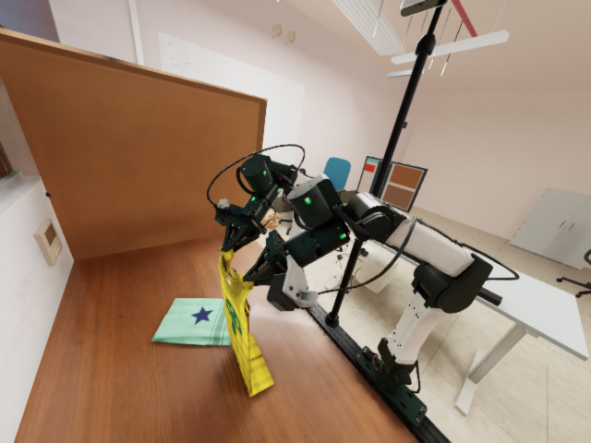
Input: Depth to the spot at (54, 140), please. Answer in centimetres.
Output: 67.8 centimetres.
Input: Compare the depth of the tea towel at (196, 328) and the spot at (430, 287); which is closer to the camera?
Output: The spot at (430, 287).
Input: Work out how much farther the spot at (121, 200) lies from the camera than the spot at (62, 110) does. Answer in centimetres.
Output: 19.8 centimetres.
